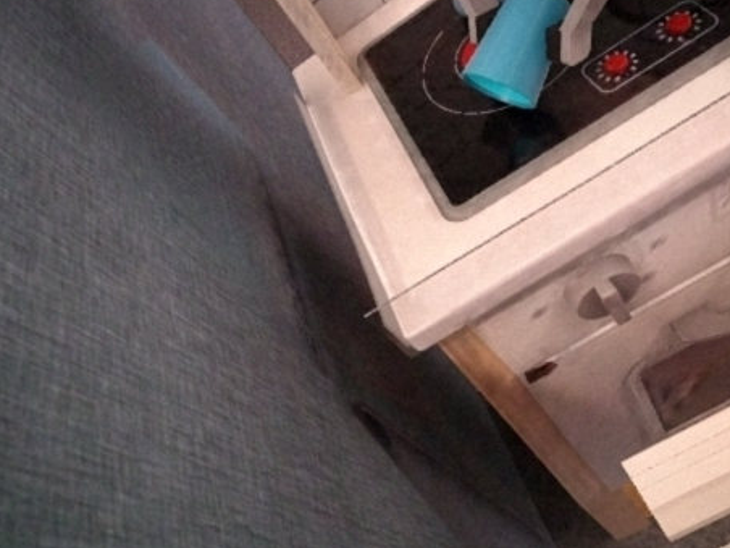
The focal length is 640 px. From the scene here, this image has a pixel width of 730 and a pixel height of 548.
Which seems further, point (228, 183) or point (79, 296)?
point (228, 183)

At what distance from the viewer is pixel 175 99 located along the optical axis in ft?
1.60

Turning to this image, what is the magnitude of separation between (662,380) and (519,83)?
293mm

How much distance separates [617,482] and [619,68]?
0.44m

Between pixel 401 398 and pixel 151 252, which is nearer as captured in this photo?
pixel 151 252

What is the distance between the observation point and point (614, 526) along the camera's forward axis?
76.2 cm

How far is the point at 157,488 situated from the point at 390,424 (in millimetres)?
300

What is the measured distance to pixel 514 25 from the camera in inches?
12.57

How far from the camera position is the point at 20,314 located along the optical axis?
215 millimetres

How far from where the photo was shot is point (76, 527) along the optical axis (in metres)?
0.19

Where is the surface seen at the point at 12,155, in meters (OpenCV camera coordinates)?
(-0.145, -0.048, 0.261)

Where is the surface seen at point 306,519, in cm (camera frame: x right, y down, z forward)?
(-2.8, 11.7, 30.9)

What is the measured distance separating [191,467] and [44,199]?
12.5cm

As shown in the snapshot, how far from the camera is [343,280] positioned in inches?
25.06

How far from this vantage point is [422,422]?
1.968ft

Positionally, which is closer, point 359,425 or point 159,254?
point 159,254

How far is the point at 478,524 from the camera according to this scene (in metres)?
0.58
